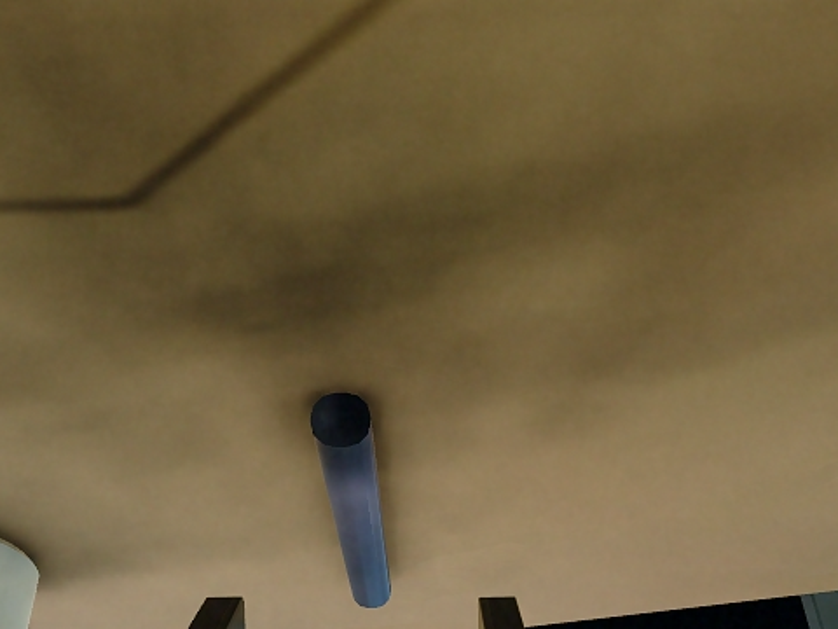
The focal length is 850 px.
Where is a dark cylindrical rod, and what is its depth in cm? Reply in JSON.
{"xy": [341, 444], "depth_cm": 15.6}
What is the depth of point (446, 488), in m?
0.196
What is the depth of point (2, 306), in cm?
13.5
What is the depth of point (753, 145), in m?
0.108
